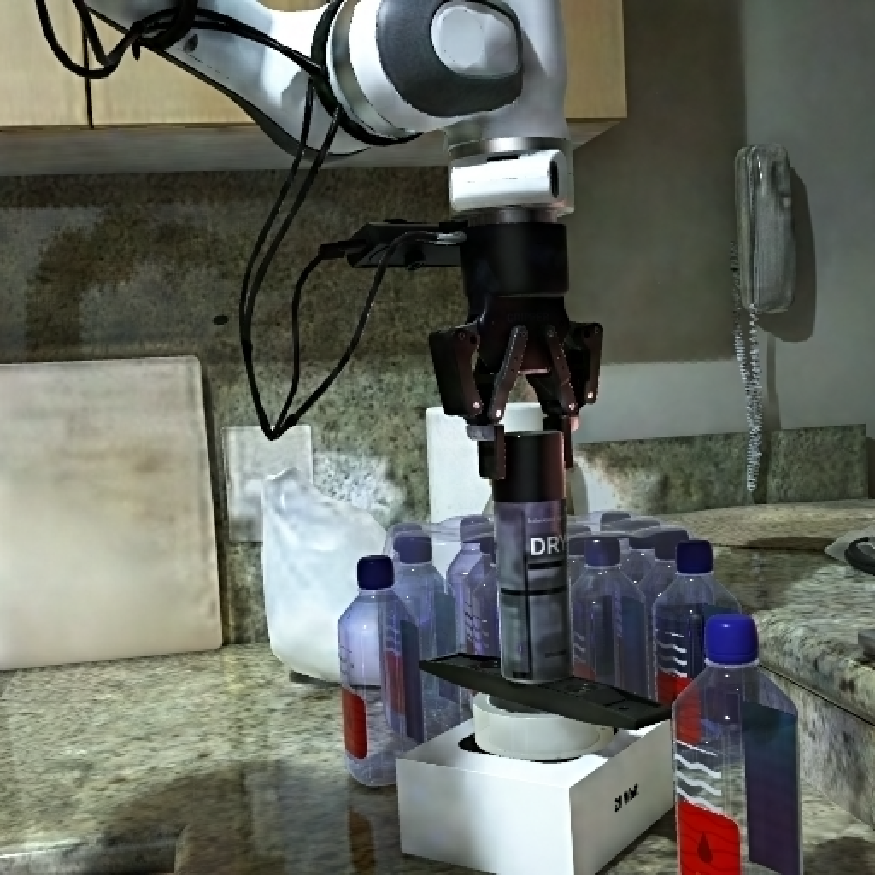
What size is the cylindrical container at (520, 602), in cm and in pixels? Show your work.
Physical size: about 12.5 cm
Opposite edges: (529, 502), (538, 683)
Size in pixels = sqrt((538 - 529)^2 + (683 - 502)^2) = 181 px
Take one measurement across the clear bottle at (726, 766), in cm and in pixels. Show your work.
Physical size: about 7.1 cm
Opposite edges: (673, 769), (799, 764)
Size in pixels = sqrt((799 - 673)^2 + (769 - 764)^2) = 126 px
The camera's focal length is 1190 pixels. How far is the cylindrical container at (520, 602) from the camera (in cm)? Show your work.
Depth = focal length * physical size / size in pixels = 1190 * 12.5 / 181 = 82.2 cm
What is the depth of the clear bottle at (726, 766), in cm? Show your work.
Depth = focal length * physical size / size in pixels = 1190 * 7.1 / 126 = 67.1 cm
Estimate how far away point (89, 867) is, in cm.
88.5
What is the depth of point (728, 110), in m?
1.62
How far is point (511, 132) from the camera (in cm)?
78.1
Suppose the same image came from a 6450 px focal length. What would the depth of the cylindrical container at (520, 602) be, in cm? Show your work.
Depth = focal length * physical size / size in pixels = 6450 * 12.5 / 181 = 445.4 cm
